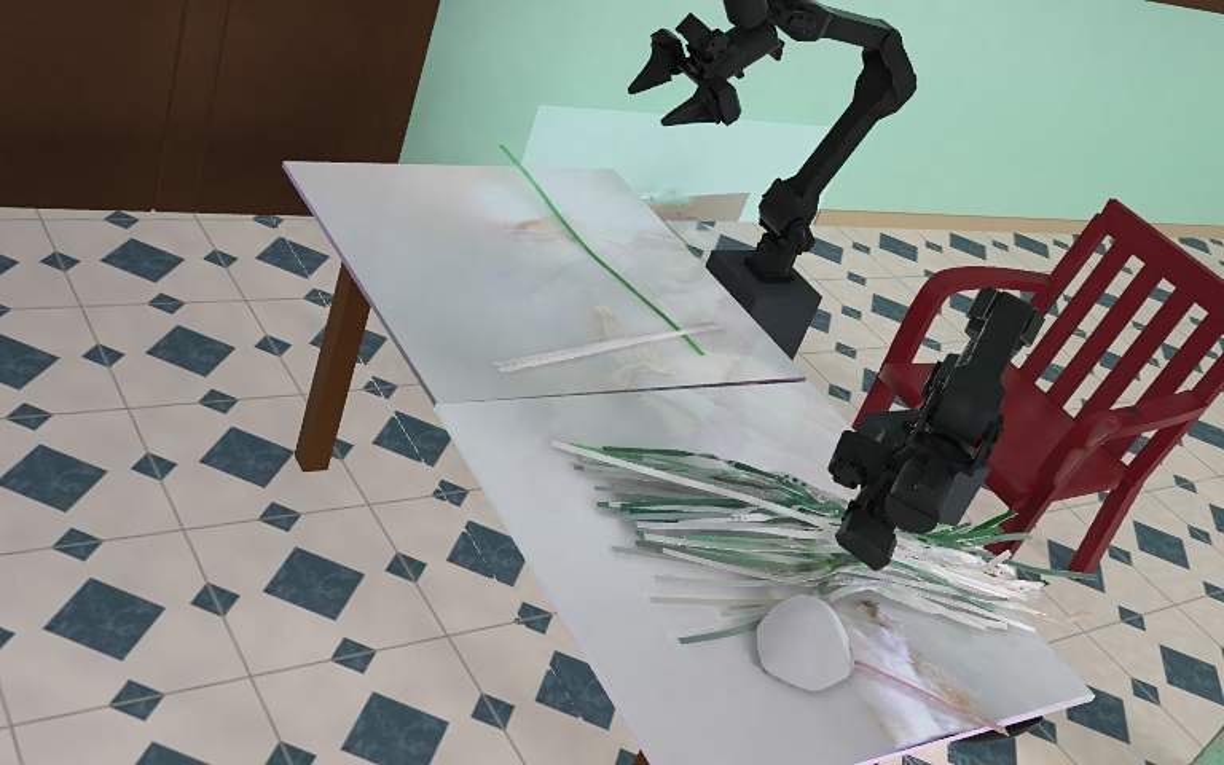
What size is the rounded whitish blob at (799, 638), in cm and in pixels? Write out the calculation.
Real size ≈ 10.9 cm
Edge pixels: (781, 602), (823, 688)
Size in the image = sqrt((823 - 781)^2 + (688 - 602)^2) = 96 px
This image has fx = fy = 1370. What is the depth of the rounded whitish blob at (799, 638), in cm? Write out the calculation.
Depth = focal length * real size / size in the image = 1370 * 10.9 / 96 = 155.6 cm
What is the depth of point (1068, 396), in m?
2.725
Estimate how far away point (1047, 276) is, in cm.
279.4
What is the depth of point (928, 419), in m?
1.456
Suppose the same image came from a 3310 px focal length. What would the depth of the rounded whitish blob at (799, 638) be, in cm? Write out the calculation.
Depth = focal length * real size / size in the image = 3310 * 10.9 / 96 = 375.8 cm
